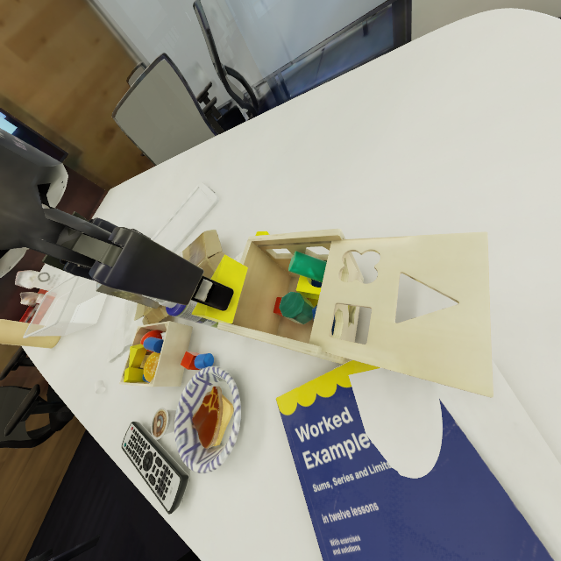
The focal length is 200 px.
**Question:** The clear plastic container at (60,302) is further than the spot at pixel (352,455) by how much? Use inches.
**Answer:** ~28.2 inches.

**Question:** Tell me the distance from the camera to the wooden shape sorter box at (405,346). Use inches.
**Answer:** ~6.6 inches.

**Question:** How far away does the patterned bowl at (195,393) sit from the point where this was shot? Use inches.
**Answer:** ~15.5 inches.

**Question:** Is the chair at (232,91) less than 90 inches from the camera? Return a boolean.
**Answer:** True

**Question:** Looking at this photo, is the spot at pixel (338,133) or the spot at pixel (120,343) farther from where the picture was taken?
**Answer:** The spot at pixel (120,343).

